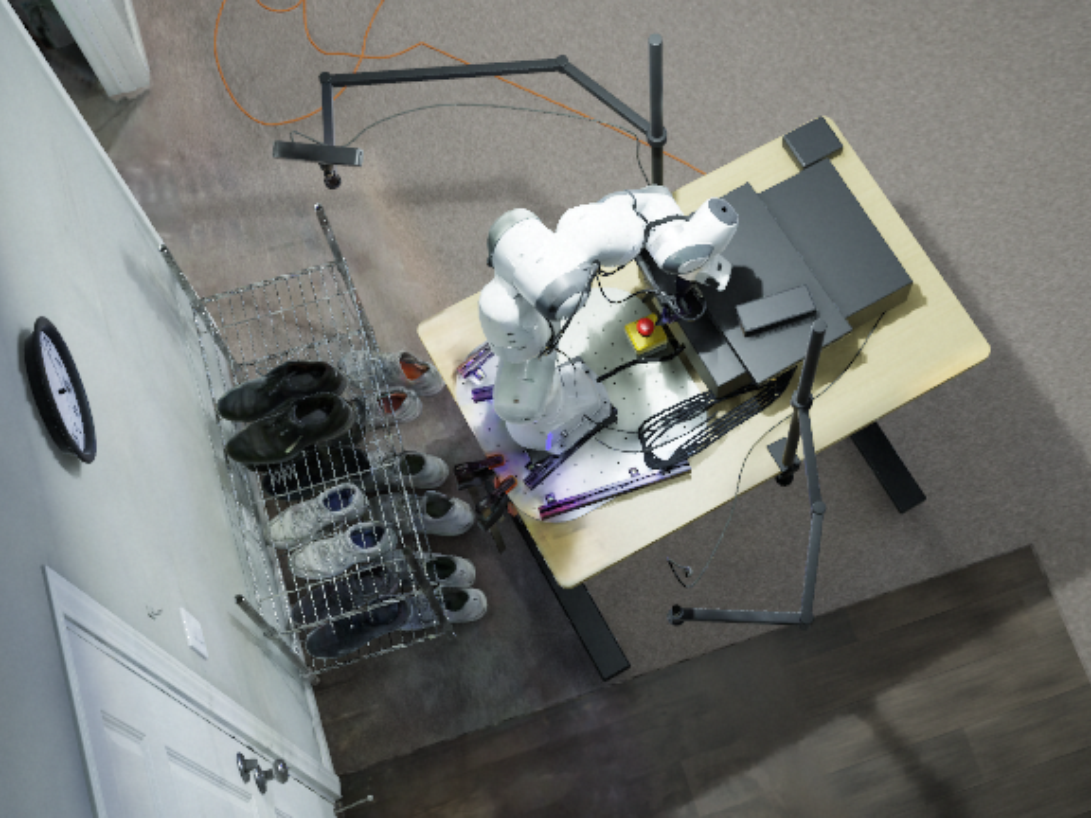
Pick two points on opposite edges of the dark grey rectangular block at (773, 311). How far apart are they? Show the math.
Physical span ≈ 16.1 cm
Endpoints: (739, 322), (812, 299)
Span in the image = √((812 − 739)² + (322 − 299)²) = 77 px
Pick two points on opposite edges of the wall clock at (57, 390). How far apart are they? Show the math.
Physical span ≈ 23.1 cm
Endpoints: (35, 322), (82, 461)
Span in the image = √((82 − 35)² + (461 − 322)²) = 147 px
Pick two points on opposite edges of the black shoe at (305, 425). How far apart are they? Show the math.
Physical span ≈ 30.2 cm
Endpoints: (238, 462), (347, 403)
Span in the image = √((347 − 238)² + (462 − 403)²) = 124 px
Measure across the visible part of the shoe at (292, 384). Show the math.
Physical span ≈ 31.6 cm
Endpoints: (216, 406), (341, 371)
Span in the image = √((341 − 216)² + (406 − 371)²) = 130 px
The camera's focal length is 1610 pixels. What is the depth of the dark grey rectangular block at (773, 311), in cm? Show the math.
Distance from the camera = focal length × physical span / span in the image = 1610 × 16.1 / 77 = 336.6 cm
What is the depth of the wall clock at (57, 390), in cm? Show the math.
Distance from the camera = focal length × physical span / span in the image = 1610 × 23.1 / 147 = 253.0 cm
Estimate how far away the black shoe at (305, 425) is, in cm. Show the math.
Distance from the camera = focal length × physical span / span in the image = 1610 × 30.2 / 124 = 392.1 cm
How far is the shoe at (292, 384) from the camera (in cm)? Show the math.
Distance from the camera = focal length × physical span / span in the image = 1610 × 31.6 / 130 = 391.4 cm
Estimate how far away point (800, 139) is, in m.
3.61
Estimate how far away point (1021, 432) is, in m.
4.55
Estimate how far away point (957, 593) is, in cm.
439.6
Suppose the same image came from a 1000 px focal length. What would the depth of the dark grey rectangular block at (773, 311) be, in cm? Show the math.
Distance from the camera = focal length × physical span / span in the image = 1000 × 16.1 / 77 = 209.1 cm
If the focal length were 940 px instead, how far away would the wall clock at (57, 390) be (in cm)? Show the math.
Distance from the camera = focal length × physical span / span in the image = 940 × 23.1 / 147 = 147.7 cm
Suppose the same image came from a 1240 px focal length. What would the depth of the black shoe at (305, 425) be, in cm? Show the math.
Distance from the camera = focal length × physical span / span in the image = 1240 × 30.2 / 124 = 302.0 cm
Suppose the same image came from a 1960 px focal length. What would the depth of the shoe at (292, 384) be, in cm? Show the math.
Distance from the camera = focal length × physical span / span in the image = 1960 × 31.6 / 130 = 476.4 cm
